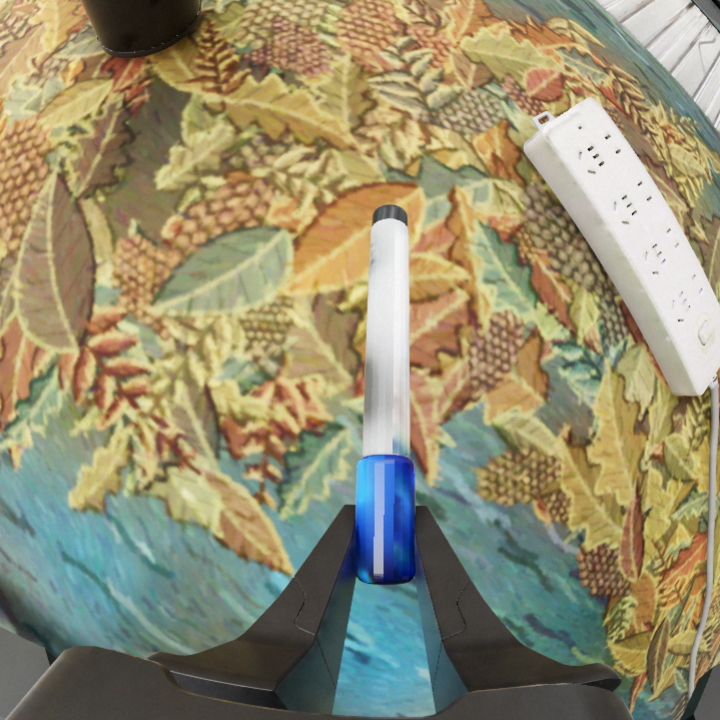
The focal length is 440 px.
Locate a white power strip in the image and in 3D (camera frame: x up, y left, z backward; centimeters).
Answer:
(575, 157), at (13.5, -13.9, -24.2)

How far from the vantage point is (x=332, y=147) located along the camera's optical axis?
0.242m

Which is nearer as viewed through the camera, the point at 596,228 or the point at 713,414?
the point at 596,228

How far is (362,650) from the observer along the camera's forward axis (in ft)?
0.741

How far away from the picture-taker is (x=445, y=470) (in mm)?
245

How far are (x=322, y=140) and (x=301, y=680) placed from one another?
260 millimetres

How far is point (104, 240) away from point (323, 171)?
134mm

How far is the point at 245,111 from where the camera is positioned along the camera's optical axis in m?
0.233

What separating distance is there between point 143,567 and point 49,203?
0.218 metres

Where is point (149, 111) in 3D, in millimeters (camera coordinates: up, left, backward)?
(154, 135, -222)

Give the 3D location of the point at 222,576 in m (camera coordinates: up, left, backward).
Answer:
(-0.121, 0.080, -0.219)

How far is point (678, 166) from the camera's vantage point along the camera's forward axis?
0.300 meters

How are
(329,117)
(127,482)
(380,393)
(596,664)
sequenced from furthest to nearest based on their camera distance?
(329,117) > (127,482) > (380,393) > (596,664)

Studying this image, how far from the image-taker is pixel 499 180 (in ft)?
0.856

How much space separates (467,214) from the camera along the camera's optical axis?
25.5cm

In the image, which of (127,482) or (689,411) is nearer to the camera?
(127,482)

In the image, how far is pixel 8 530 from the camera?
195 millimetres

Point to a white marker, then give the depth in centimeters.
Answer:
(390, 435), 12.5 centimeters

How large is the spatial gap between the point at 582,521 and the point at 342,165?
0.927 feet
